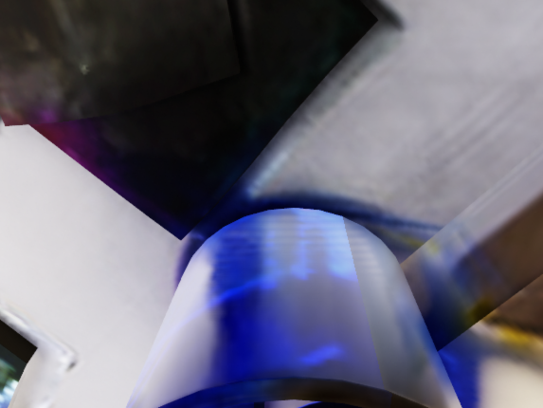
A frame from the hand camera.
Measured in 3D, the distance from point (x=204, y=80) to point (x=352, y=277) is 46 millimeters.
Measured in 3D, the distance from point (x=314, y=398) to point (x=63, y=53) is 76 millimeters.
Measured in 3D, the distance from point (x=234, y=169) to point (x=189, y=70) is 23 millimeters.
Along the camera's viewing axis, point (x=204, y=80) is 91 millimeters out.
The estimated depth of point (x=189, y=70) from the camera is 90 millimeters.
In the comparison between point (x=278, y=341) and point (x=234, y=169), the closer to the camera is point (x=278, y=341).
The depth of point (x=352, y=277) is 84 millimeters.
